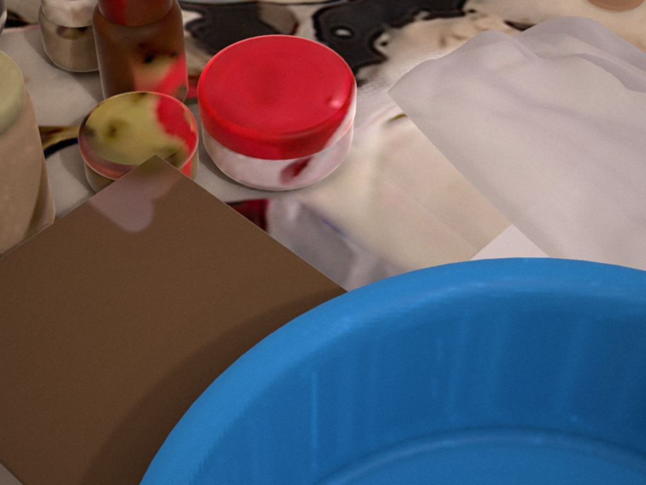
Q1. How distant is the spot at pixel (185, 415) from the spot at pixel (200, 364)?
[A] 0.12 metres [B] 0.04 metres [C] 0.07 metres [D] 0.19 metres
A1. [C]

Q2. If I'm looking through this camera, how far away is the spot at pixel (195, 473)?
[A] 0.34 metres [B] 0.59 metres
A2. [A]

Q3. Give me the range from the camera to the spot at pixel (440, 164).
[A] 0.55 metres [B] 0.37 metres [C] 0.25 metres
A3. [A]

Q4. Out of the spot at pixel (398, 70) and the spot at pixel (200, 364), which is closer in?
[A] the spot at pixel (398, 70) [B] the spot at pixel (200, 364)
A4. [B]

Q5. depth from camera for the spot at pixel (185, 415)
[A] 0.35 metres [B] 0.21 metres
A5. [A]

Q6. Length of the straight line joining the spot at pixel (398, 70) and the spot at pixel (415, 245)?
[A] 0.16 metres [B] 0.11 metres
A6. [B]

